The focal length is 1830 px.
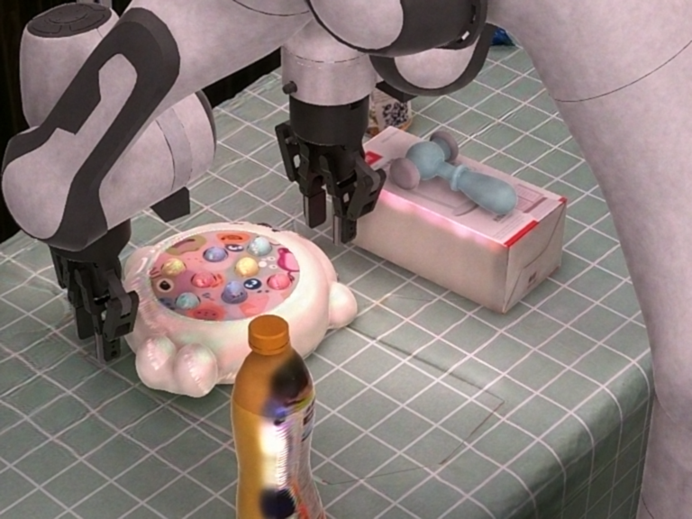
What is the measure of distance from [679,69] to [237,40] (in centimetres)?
31.7

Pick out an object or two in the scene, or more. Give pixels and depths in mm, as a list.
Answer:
- light blue handled toy (480, 188): 1722 mm

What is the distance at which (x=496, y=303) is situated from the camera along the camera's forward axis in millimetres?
1734

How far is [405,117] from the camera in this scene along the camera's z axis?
1981mm

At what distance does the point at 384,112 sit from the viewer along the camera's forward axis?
77.27 inches

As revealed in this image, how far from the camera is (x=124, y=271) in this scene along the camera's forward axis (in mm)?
1773

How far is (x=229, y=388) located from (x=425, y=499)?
222 millimetres

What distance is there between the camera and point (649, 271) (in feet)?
3.785

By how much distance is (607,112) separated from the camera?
1.113 m

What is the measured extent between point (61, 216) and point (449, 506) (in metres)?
0.415

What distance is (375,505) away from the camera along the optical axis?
5.032 ft

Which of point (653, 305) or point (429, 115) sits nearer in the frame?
point (653, 305)

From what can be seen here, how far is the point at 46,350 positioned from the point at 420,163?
0.395 meters

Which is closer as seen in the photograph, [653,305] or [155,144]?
[653,305]

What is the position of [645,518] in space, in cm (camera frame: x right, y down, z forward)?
(21.8, 18.9, 133.2)

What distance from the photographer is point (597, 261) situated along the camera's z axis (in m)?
1.805

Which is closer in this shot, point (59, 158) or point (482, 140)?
point (59, 158)

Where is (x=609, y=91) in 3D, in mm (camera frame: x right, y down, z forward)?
(159, -101, 1104)
